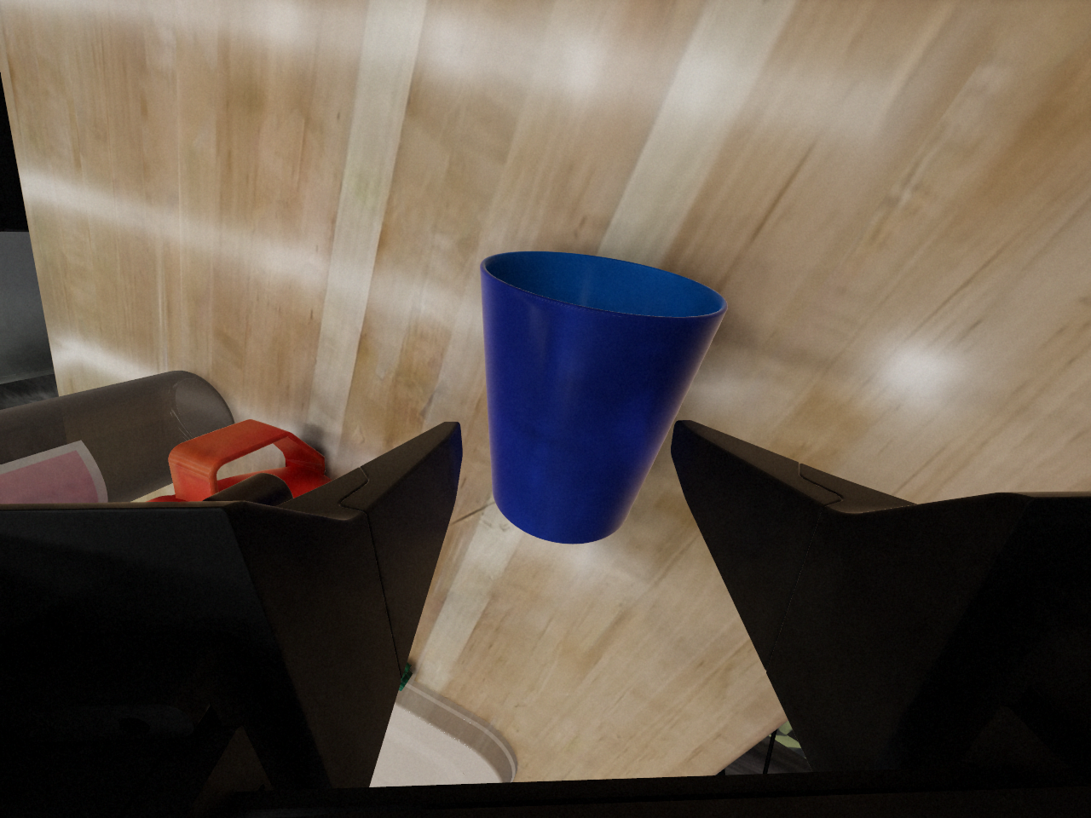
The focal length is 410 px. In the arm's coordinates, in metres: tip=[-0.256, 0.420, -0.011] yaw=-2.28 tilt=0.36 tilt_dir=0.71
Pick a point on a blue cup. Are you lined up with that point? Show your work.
Blue cup: at (622, 384)
Going straight down, the gripper lands at: (579, 421)
Offset right in the image ≈ 0.012 m
Offset up in the image ≈ 0.013 m
Image right, in the arm's axes = (cos(yaw), sin(yaw)) = (cos(-2.28), sin(-2.28)) = (-0.651, -0.759)
Image up, in the arm's axes = (-sin(yaw), cos(yaw)) = (0.759, -0.651)
Move = offset right * image right + offset up * image up = 0.012 * (-0.651, -0.759) + 0.013 * (0.759, -0.651) = (0.002, -0.018) m
New position = tip + move = (-0.256, 0.420) + (0.002, -0.018) = (-0.254, 0.402) m
Length of the move = sqrt(0.002^2 + (-0.018)^2) = 0.018 m
Lined up (within 0.02 m)? 0.018 < 0.02, so yes
